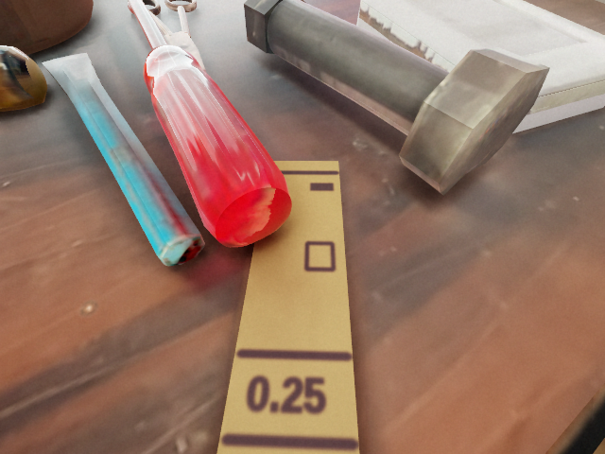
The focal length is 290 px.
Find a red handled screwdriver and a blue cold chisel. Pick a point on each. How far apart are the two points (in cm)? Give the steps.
Red handled screwdriver: pixel (221, 149), depth ≈ 8.5 cm
Blue cold chisel: pixel (153, 215), depth ≈ 9.0 cm
Offset across the image ≈ 2.9 cm
Depth offset = 9.0 - 8.5 = 0.5 cm
Total distance = √(offset across the image² + depth offset²) = √(2.9² + 0.5²) = 2.9 cm
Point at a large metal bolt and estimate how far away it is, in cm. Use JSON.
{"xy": [343, 54], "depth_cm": 12.2}
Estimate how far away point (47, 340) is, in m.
0.081
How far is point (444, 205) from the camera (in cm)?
11.5
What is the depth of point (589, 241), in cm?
10.8
